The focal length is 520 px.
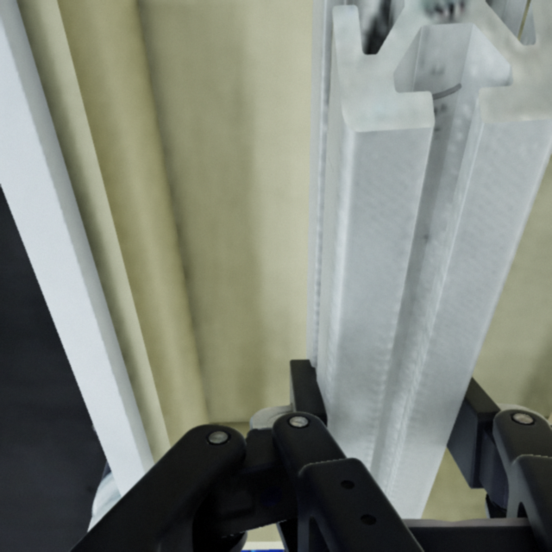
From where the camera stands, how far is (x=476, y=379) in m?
0.412

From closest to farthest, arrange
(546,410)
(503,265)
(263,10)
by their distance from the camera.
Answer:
1. (503,265)
2. (263,10)
3. (546,410)

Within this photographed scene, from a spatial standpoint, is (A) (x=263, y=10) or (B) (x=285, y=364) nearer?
(A) (x=263, y=10)

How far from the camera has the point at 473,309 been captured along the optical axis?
4.44 inches

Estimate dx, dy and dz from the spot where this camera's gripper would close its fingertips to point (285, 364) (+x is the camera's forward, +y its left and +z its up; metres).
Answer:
(0.233, 0.023, -0.033)

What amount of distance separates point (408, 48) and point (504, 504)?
0.102m

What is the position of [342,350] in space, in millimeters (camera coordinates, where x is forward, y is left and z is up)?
(118, -15, -17)

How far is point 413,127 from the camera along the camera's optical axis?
3.27 inches

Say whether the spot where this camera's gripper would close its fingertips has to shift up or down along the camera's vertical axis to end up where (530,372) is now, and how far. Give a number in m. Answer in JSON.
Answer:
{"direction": "down", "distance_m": 0.040}

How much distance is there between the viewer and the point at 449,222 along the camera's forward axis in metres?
0.100

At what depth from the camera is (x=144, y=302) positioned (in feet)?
0.803

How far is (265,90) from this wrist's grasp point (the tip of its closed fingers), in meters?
0.172

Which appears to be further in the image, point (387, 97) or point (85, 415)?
point (85, 415)

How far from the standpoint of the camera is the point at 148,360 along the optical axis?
0.250 m

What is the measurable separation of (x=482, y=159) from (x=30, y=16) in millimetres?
141

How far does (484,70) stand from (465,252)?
0.033 m

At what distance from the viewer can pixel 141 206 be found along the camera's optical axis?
0.799 ft

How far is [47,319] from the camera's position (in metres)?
1.340

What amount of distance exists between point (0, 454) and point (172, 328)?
5.686 ft

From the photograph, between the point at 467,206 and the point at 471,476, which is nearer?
the point at 467,206

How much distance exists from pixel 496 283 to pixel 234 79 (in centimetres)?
20.1

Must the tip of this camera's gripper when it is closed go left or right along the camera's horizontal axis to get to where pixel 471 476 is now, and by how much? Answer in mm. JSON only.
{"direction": "right", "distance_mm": 19}

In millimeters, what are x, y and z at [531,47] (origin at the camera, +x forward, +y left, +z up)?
(85, -42, 37)

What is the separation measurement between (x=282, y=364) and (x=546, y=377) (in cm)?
20.9

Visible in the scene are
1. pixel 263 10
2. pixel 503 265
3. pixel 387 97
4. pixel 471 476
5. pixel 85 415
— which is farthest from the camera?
pixel 85 415

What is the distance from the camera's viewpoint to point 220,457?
10.7cm

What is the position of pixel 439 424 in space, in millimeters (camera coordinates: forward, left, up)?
(142, -45, -41)
